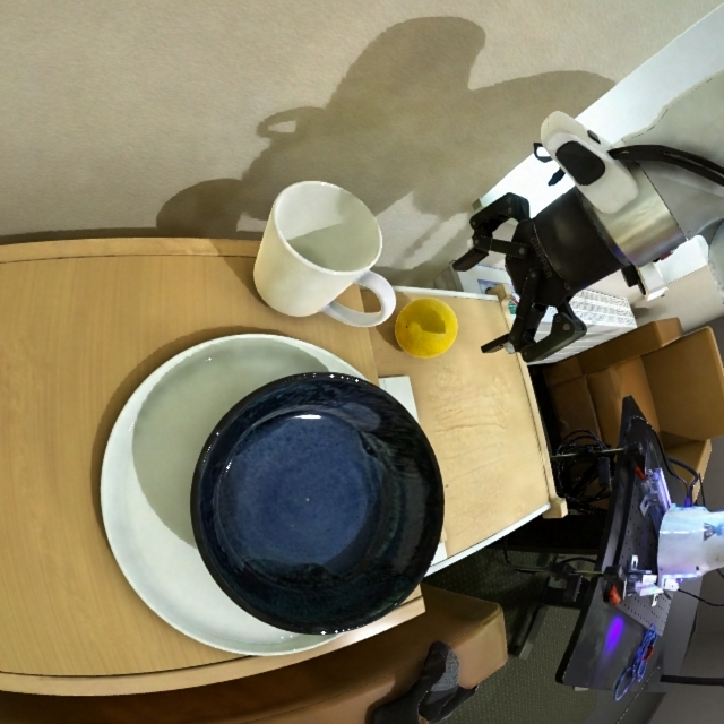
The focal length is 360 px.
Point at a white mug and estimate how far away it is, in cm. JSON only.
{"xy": [304, 251], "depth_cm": 34.8}
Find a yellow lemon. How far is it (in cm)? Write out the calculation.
Location: (434, 330)
Endpoints: (412, 355), (440, 300)
Size in the image = √((440 - 412)² + (355 - 300)²) = 62 px
Real size ≈ 6.9 cm
Depth = focal length · real size / size in the image = 360 · 6.9 / 62 = 40.1 cm
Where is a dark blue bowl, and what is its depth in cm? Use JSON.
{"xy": [328, 513], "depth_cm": 27.5}
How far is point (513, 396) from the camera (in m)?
0.504
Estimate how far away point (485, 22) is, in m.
0.210
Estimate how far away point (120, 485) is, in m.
0.215
